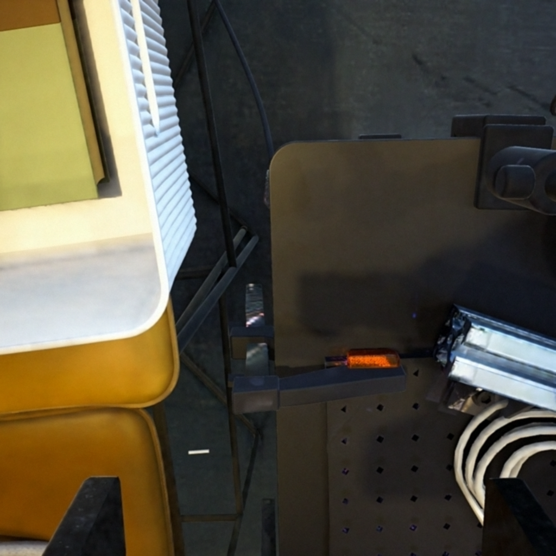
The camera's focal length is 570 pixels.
Prompt: What is the fingertip distance to the leather chair @ [126, 384]? Use cm. No need to be exact.
Response: 33

Prompt: Is the white cable coil @ [531, 428] located on the left relative to the gripper in this image?
Response: no

Prompt: Check whether pixel [354, 179] sits less than 10 centimetres away from the jaw tips.
Response: no

Prompt: How much lateral travel brings the tool tip in line with pixel [433, 372]? Use cm. No need to be exact. Positive means left.
Response: -10

Prompt: How should I move, left or right, to get my gripper in line with pixel [380, 379]?
Response: right

